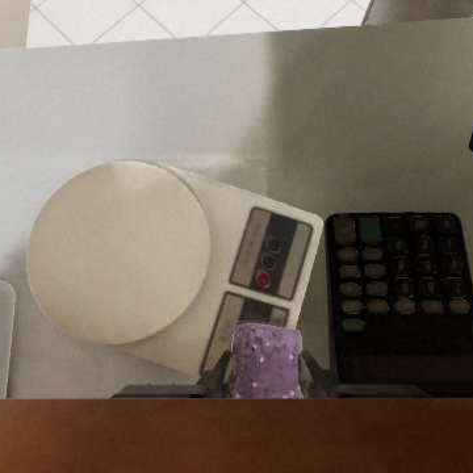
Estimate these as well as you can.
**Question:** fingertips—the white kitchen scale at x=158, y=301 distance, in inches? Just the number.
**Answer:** 3.8

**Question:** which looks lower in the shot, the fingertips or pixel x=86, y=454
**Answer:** pixel x=86, y=454

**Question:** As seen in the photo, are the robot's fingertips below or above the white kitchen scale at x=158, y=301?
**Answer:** below

